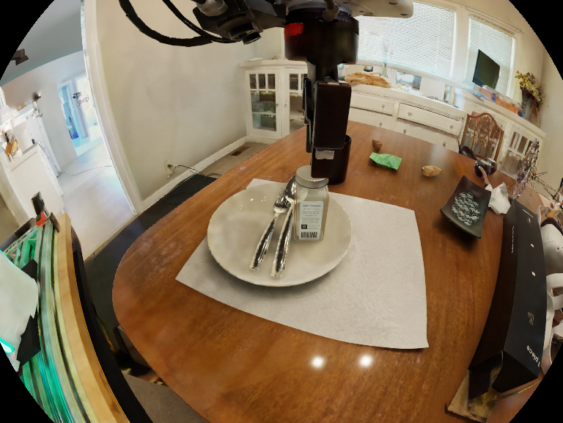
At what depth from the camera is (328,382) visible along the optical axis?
0.170 m

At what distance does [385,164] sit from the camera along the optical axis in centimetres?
50.3

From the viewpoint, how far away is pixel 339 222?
334 mm

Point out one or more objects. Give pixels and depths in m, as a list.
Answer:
- fork (260, 246): 0.303 m
- long black box (520, 255): 0.182 m
- silver spoon (286, 230): 0.310 m
- dark tray (482, 203): 0.364 m
- green packet (389, 159): 0.506 m
- square glass spice jar (308, 219): 0.289 m

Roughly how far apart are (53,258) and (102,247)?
1.545 meters

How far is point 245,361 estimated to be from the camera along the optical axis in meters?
0.192

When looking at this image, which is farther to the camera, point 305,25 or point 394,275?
point 394,275

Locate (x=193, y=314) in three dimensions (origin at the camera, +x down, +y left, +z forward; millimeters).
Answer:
(131, 111, 234)

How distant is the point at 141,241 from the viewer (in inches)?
12.97

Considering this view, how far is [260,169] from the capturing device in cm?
50.9

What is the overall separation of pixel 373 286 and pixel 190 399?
0.265 m

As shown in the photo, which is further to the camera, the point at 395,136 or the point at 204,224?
the point at 395,136

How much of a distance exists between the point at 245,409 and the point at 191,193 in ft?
6.321

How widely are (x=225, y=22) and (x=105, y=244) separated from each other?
1.934 m

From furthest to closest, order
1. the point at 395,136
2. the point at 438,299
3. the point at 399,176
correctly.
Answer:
1. the point at 395,136
2. the point at 399,176
3. the point at 438,299

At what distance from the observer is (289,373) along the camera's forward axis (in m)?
0.182

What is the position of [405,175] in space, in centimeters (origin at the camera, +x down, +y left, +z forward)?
(-9.2, -31.8, 48.3)

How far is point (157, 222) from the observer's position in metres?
0.369
